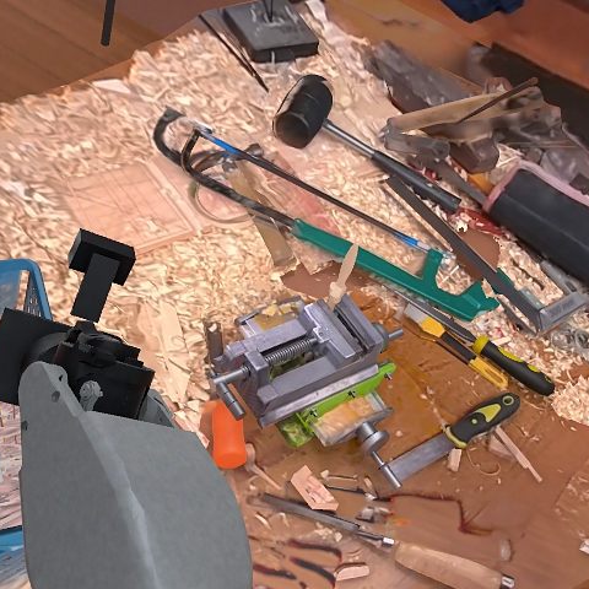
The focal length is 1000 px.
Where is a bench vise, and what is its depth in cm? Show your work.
Position in the image: (329, 352)
Opposite edges: (296, 447), (359, 309)
Apparent span = sqrt((359 - 296)**2 + (447 - 309)**2) = 152 px
Real span ~ 16.2 cm
Depth = focal length * real span / apparent span = 1000 * 16.2 / 152 = 106.6 cm
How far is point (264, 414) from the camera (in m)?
0.986
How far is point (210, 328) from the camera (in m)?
1.120
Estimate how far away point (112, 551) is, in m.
0.522
